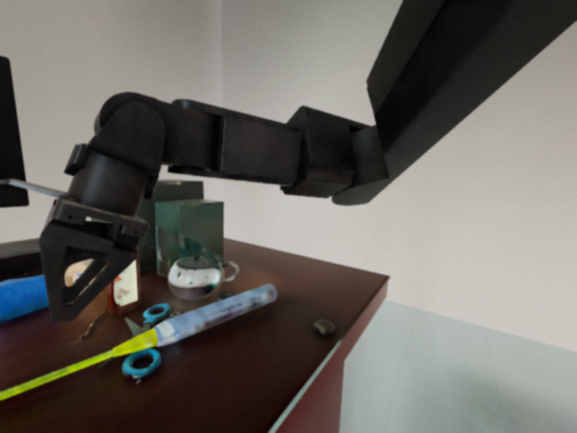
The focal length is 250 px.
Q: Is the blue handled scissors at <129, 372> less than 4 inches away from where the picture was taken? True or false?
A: False
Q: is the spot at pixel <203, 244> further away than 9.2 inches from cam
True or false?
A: True
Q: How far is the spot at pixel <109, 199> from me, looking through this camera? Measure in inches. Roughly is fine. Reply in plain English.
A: Close to 9 inches.
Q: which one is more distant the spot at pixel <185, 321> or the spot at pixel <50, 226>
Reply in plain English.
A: Farther: the spot at pixel <185, 321>
